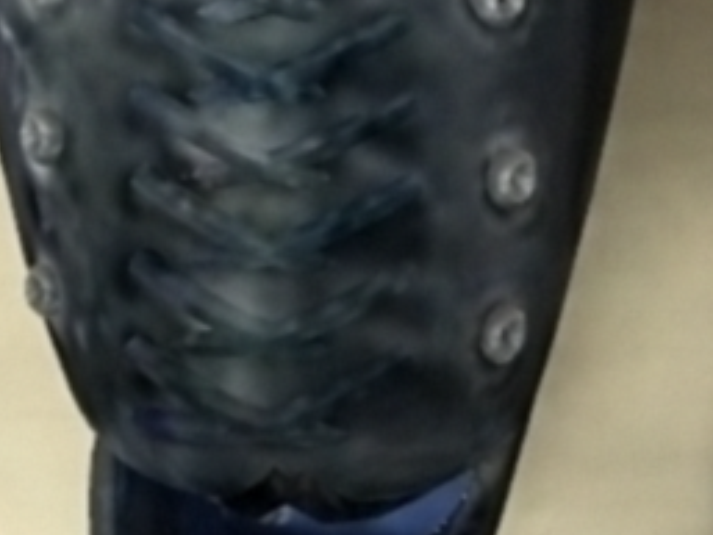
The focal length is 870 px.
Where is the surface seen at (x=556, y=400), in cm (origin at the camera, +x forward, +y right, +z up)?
(18.3, 4.3, -2.8)

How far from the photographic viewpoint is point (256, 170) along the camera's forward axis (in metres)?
0.07

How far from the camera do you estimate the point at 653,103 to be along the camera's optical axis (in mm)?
142

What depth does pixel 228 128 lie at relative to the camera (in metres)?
0.07

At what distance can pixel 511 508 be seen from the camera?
0.667ft

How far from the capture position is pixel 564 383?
18.0 cm

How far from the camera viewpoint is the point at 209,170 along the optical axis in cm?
7.3

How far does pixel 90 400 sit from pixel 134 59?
3.3 centimetres

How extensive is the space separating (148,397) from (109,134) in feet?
0.08

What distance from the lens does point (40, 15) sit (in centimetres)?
8.1

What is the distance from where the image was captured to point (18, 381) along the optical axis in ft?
0.62

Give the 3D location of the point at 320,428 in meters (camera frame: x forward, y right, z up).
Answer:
(0.074, -0.003, -0.013)

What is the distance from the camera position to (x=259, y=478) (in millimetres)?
77

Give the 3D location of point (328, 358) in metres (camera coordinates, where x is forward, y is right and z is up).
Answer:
(0.073, -0.002, -0.008)

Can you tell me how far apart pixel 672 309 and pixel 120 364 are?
12.0cm
